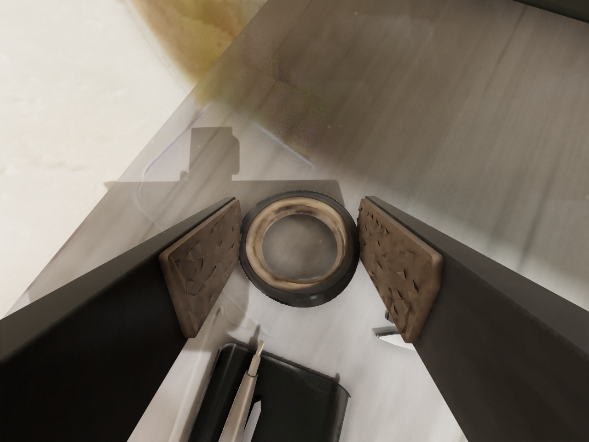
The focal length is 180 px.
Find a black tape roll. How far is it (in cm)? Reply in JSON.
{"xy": [254, 260], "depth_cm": 7.5}
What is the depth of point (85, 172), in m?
0.167
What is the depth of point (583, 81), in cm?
12.6
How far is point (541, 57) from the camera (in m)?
0.132
